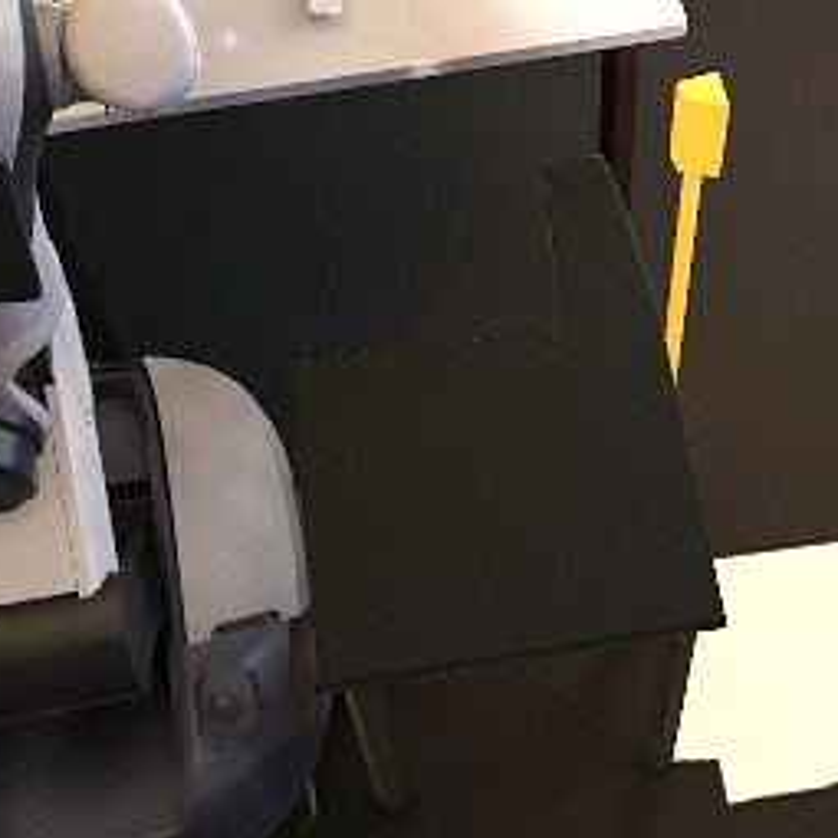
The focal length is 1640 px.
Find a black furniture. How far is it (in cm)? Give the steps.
Pixel: (425, 461)
Edges: (306, 530), (690, 446)
Size in pixels = √((690 - 306)² + (530 - 446)²) = 393 px
Actual size ≈ 45.0 cm
Depth = focal length · actual size / size in pixels = 1640 · 45.0 / 393 = 187.8 cm
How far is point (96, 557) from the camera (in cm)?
189.1
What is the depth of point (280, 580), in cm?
209.7
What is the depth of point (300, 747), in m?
2.09
